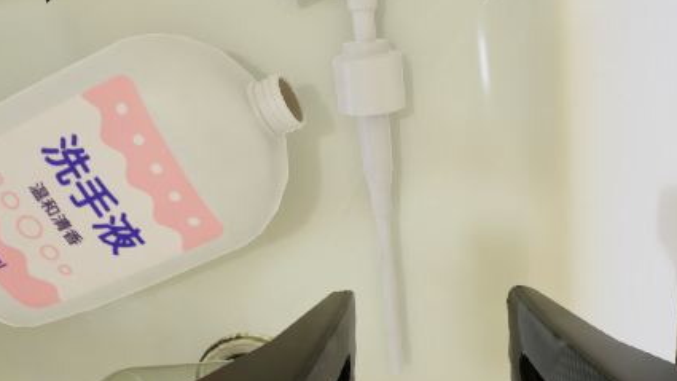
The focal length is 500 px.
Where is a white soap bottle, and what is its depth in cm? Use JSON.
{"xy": [142, 208], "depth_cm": 18.9}
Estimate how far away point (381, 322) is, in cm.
26.7
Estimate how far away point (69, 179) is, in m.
0.19
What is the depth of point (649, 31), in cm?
11.6
